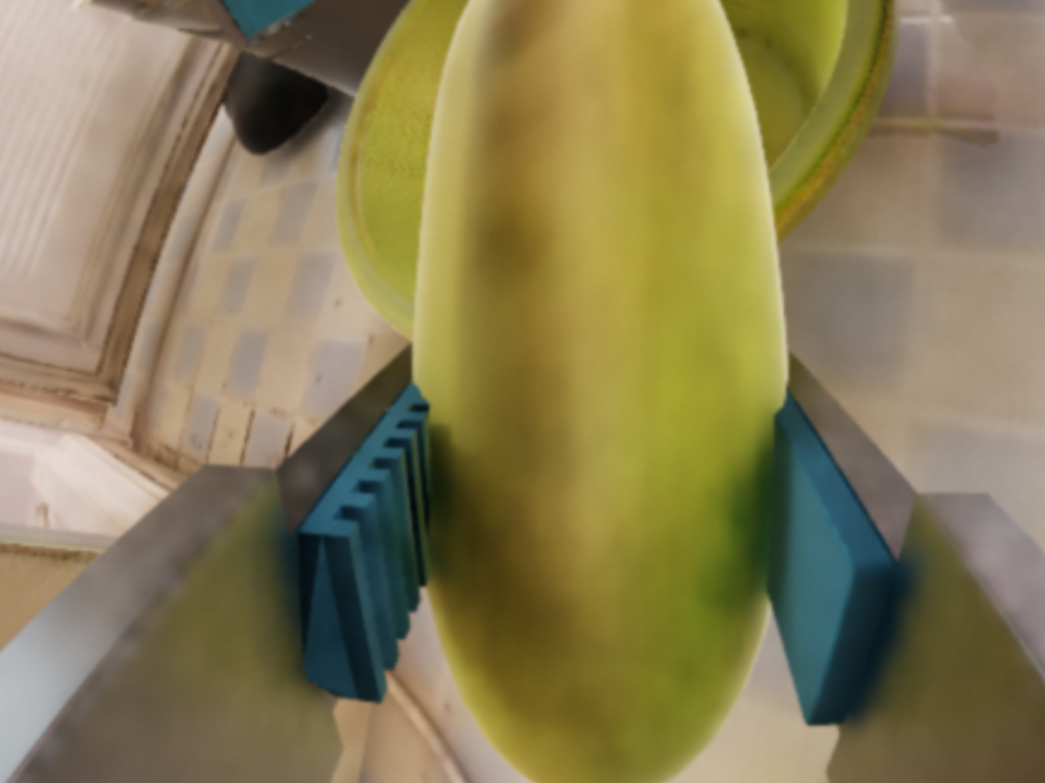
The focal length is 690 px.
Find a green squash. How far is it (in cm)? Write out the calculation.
Location: (590, 51)
Edges: (412, 355), (785, 355)
Span in the image = 785 − 412 = 373 px
Actual span ≈ 3.8 cm
Distance from the camera = focal length × actual span / span in the image = 690 × 3.8 / 373 = 7.0 cm
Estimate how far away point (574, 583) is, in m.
0.057
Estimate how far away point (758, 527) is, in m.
0.062
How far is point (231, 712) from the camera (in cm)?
3.4
